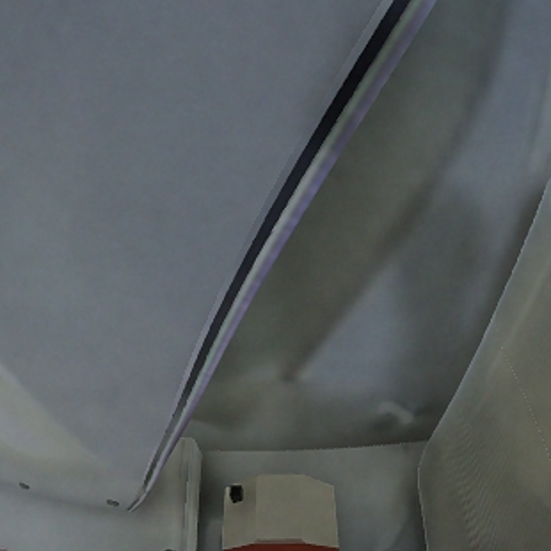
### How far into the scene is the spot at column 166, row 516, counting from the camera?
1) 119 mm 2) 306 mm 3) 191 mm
1) 119 mm

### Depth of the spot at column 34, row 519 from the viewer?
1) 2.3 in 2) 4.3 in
2) 4.3 in

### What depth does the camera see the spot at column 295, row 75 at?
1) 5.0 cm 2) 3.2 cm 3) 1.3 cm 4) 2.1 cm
2) 3.2 cm

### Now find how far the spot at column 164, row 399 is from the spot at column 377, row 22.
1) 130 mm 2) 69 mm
2) 69 mm

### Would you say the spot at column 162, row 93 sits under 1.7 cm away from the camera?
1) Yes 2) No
2) No

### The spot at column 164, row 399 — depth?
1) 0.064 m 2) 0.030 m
1) 0.064 m

